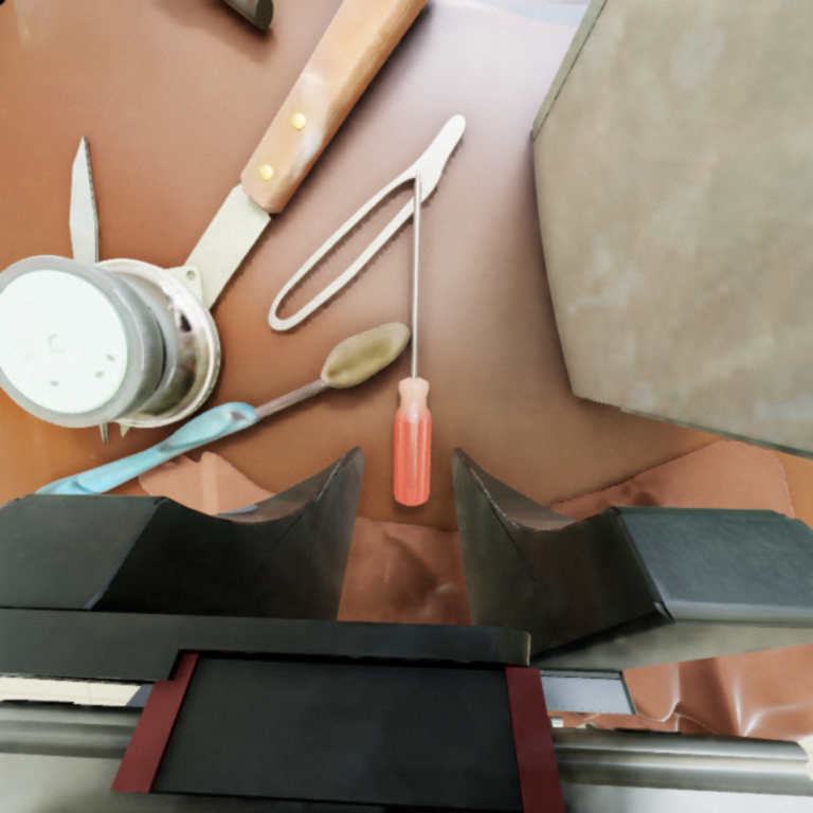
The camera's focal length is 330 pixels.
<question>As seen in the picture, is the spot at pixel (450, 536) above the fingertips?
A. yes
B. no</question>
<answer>B</answer>
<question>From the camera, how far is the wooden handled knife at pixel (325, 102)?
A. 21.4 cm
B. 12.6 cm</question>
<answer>B</answer>
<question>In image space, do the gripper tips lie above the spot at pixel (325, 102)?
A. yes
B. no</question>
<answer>B</answer>
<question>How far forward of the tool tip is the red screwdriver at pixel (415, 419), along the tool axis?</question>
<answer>0.8 cm</answer>
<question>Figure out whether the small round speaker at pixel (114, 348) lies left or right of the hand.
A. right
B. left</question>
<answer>B</answer>
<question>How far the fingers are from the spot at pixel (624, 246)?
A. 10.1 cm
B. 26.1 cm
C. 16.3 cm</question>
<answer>A</answer>
